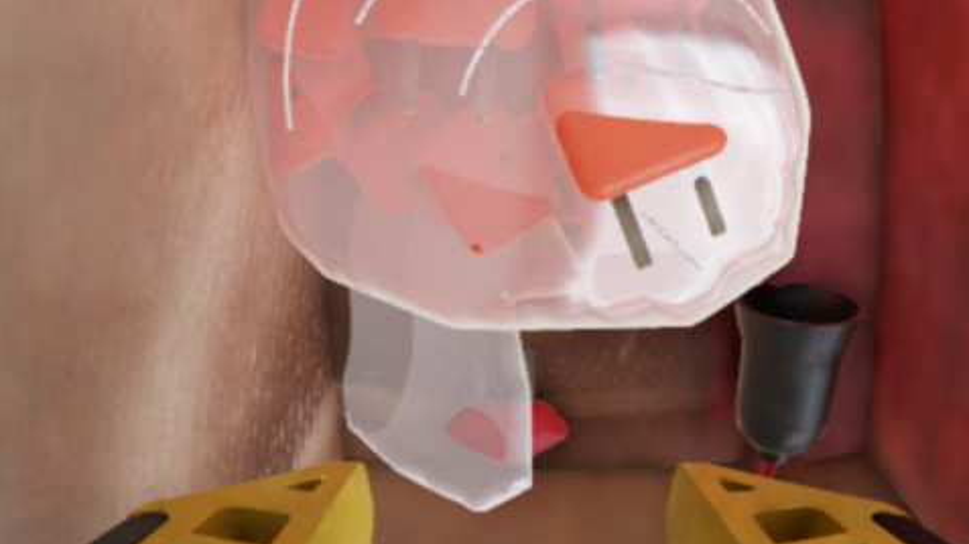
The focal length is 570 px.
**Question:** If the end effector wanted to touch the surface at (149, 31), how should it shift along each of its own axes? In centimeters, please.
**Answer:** 7.7 cm to the left, then 7.5 cm up, then 3.9 cm forward

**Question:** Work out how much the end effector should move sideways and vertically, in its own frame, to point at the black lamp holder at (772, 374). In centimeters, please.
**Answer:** 7.4 cm to the right, then 2.1 cm down

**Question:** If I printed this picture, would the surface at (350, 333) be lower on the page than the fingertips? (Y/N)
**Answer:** N

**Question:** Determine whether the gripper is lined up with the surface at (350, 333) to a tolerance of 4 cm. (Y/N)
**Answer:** N

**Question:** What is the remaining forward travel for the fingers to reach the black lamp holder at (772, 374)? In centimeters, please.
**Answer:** 5.9 cm

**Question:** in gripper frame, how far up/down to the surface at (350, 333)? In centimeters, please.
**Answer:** 3.1 cm down

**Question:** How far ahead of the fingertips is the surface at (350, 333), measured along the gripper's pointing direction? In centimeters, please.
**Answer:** 10.0 cm

